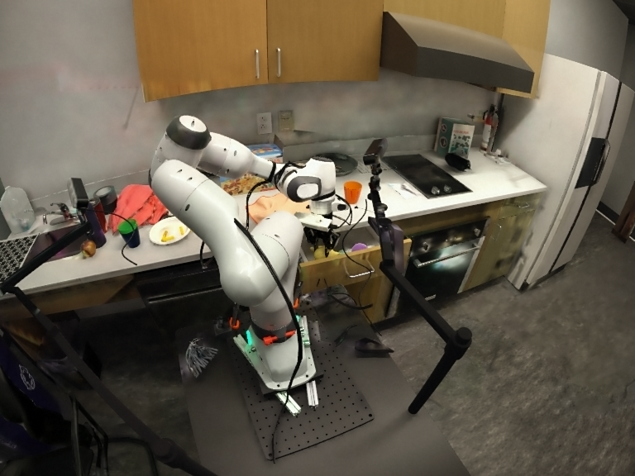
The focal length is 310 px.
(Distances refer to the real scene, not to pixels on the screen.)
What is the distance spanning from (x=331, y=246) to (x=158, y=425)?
1297 millimetres

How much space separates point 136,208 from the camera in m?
1.134

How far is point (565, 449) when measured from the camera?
104.8 centimetres

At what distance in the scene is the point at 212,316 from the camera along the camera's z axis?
3.971ft

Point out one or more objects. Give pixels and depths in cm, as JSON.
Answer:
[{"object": "chair", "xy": [11, 395], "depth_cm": 57.8}, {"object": "cupboard door", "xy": [515, 230], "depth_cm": 174.8}, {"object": "freezer door", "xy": [570, 211], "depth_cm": 160.8}]

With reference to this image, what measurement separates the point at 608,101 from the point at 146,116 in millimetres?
2559

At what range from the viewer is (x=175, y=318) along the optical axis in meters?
1.148

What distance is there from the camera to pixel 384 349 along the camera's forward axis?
2.826 feet

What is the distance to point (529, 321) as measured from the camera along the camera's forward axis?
1.823 metres

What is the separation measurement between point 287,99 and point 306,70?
0.411 metres

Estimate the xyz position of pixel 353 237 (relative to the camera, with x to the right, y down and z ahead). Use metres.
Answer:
(0.162, -0.002, 1.389)

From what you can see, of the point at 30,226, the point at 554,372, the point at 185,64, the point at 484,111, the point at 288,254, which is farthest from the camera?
the point at 484,111

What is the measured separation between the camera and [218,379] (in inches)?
31.65

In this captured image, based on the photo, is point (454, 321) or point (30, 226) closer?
point (30, 226)

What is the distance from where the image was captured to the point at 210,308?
3.868ft

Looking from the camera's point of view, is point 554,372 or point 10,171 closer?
point 10,171

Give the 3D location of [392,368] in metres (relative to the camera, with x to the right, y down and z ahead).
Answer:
(0.222, 0.389, 0.847)

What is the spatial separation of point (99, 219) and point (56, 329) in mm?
720
